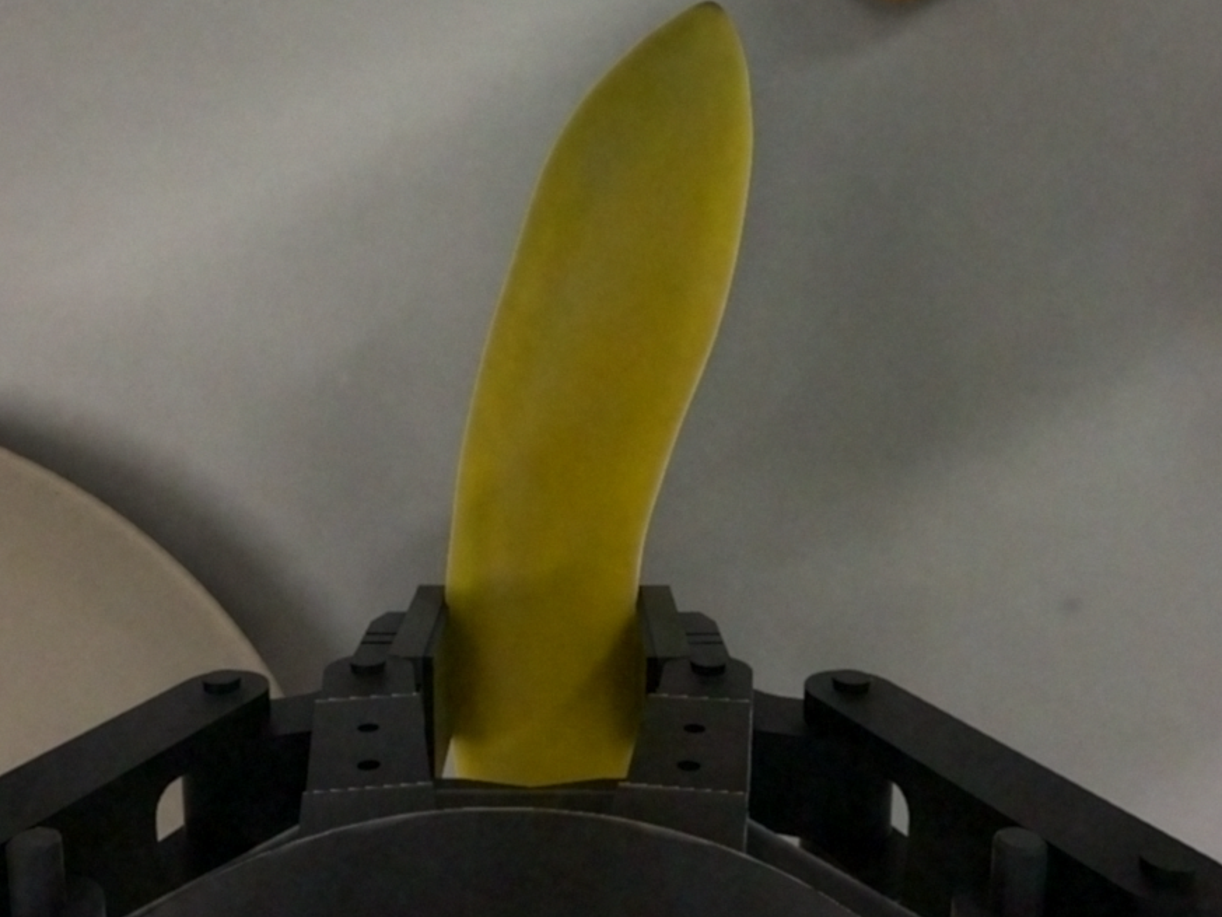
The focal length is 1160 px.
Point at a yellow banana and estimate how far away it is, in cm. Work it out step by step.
Location: (531, 527)
Edge pixels: (480, 367), (685, 410)
Apparent span = √((685 - 480)² + (410 - 367)²) = 209 px
Real span ≈ 3.2 cm
Distance from the camera = focal length · real span / apparent span = 1160 · 3.2 / 209 = 17.8 cm
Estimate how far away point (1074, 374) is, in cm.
25.3
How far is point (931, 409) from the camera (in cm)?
25.3
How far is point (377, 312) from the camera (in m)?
0.25
